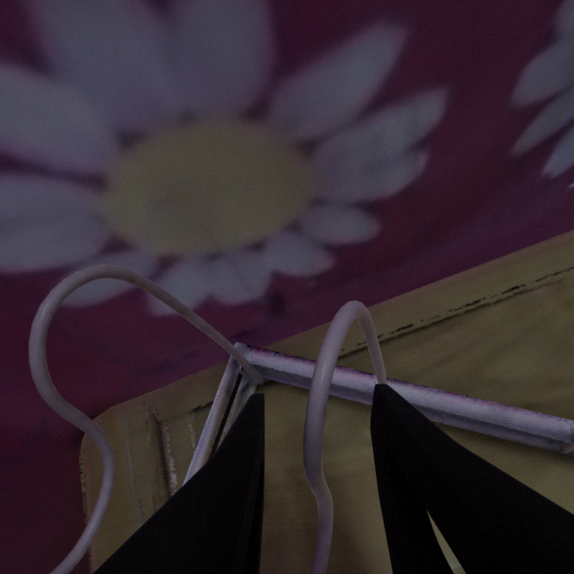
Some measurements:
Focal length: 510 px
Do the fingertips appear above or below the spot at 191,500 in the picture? above
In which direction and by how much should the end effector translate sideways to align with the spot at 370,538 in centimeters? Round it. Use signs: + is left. -4
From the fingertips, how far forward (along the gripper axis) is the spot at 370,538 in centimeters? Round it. 8
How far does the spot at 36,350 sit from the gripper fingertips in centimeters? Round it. 8
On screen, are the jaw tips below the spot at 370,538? no
